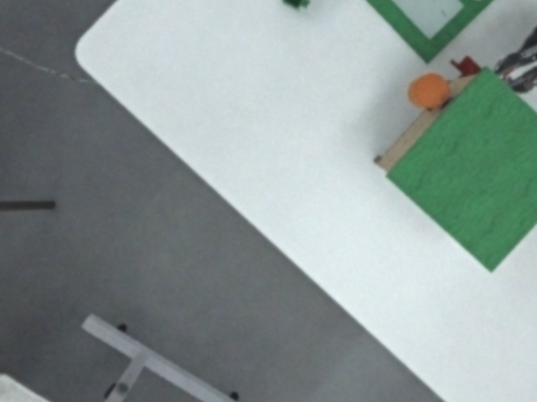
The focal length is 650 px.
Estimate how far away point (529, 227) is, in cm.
84.2
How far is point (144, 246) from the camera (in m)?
1.796
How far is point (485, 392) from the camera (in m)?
1.057
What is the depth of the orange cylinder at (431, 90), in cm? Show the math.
True size ≈ 5.6 cm
Edge pixels: (409, 98), (448, 85)
Size in the image = √((448 − 409)² + (98 − 85)²) = 41 px
Distance from the camera = focal length × true size ÷ size in the image = 650 × 5.6 ÷ 41 = 88.8 cm
